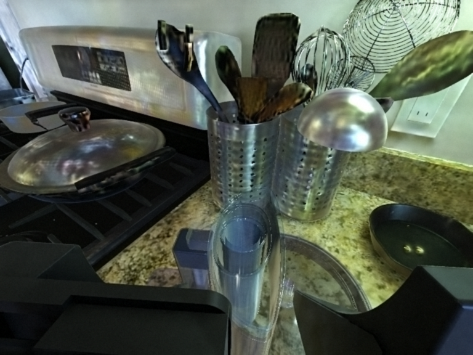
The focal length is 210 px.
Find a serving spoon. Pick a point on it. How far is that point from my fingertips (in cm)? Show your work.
Where the fingertips would meet: pixel (240, 291), depth ≈ 14.9 cm
Serving spoon: pixel (429, 75), depth ≈ 23.4 cm
Ahead = object depth - fingertip depth = 23.4 - 14.9 = 8.5 cm
Right of the fingertips ≈ 21.1 cm
Down from the fingertips ≈ -19.4 cm
Straight-line distance = √(ahead² + right² + down²) = √(8.5² + 21.1² + (-19.4)²) = 29.9 cm
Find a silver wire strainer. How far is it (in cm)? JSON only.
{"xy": [452, 8], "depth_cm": 25.7}
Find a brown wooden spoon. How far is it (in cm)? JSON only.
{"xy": [278, 100], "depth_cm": 28.3}
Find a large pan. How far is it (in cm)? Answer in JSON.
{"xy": [87, 187], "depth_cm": 25.7}
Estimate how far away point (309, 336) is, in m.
0.113
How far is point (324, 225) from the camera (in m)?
0.382
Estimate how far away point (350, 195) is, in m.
0.452
